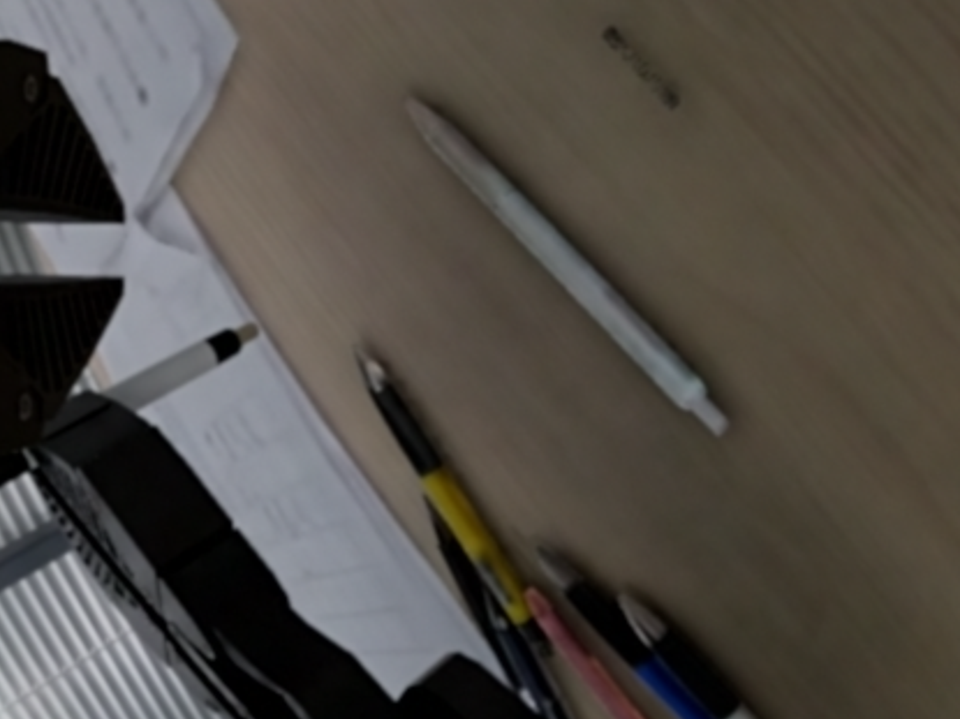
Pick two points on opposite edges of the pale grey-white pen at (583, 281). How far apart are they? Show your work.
Physical size ≈ 13.7 cm
Opposite edges: (405, 95), (724, 429)
Apparent size = sqrt((724 - 405)^2 + (429 - 95)^2) = 462 px
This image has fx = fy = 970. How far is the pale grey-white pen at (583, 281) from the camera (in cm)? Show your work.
Distance from the camera = focal length * physical size / apparent size = 970 * 13.7 / 462 = 28.8 cm
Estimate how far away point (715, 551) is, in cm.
28.4
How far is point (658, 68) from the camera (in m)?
0.23
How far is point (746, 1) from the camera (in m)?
0.21
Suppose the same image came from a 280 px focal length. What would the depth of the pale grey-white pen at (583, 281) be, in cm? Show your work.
Distance from the camera = focal length * physical size / apparent size = 280 * 13.7 / 462 = 8.3 cm
